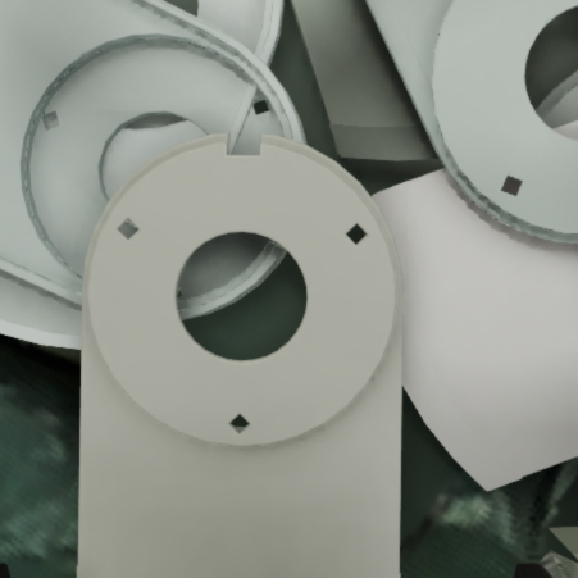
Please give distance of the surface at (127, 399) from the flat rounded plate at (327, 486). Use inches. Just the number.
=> 1.5
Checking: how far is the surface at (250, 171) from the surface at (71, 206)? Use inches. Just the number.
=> 1.6
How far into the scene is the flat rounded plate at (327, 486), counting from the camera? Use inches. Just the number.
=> 6.5
